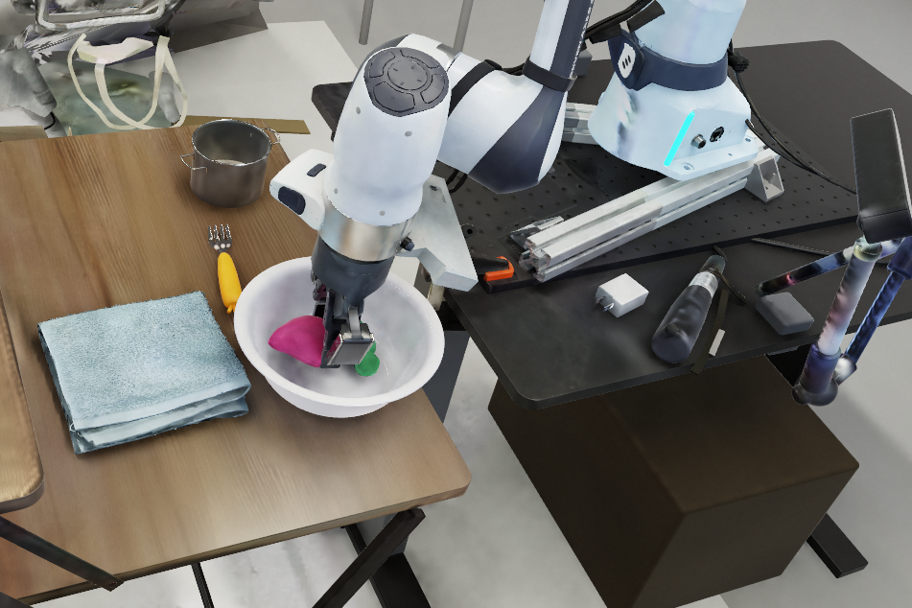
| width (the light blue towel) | 17.2 cm |
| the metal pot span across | 9.1 cm |
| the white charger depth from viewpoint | 120.1 cm |
